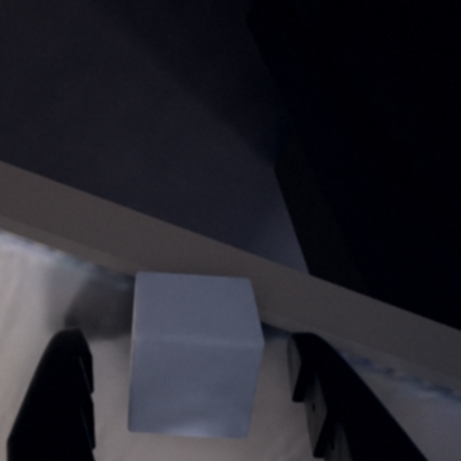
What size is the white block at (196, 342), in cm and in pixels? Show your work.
True span ≈ 2.6 cm
Endpoints: (191, 435), (201, 275)
Apparent span = √((201 - 191)² + (435 - 275)²) = 160 px
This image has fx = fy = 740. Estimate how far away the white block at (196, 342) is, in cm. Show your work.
Distance from the camera = focal length · true span / apparent span = 740 · 2.6 / 160 = 12.0 cm
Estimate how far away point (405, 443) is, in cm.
10.7
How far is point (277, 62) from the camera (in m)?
0.648
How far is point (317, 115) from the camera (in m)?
0.504
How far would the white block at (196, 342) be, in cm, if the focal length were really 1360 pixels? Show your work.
Distance from the camera = focal length · true span / apparent span = 1360 · 2.6 / 160 = 22.1 cm
